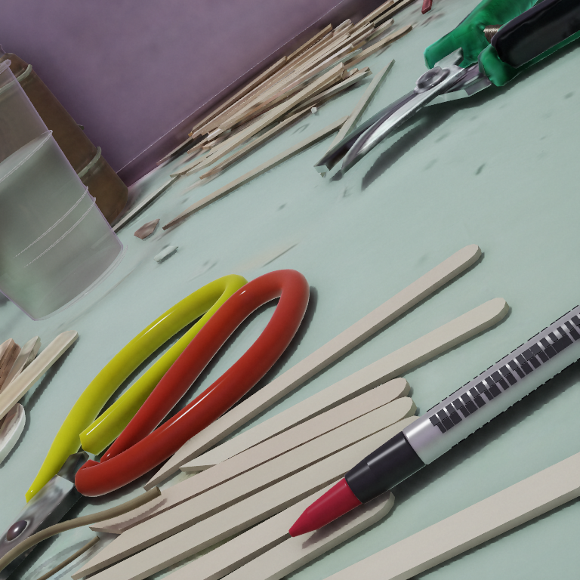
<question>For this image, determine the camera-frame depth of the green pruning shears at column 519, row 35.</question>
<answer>39.6 cm.</answer>
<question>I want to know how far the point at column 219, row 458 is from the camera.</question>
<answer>30.0 cm.</answer>
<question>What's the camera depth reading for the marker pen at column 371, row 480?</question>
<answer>23.2 cm.</answer>
